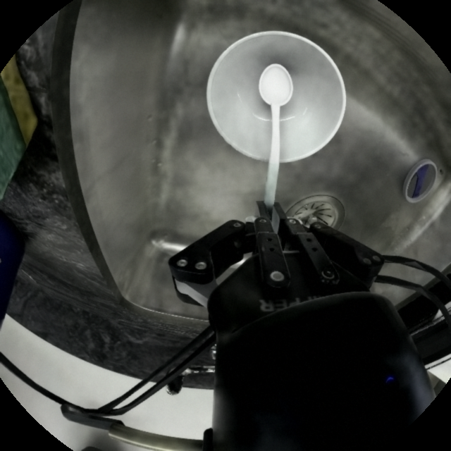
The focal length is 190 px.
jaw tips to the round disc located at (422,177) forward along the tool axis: 5 cm.
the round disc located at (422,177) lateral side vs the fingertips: Right.
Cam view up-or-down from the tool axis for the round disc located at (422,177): Up.
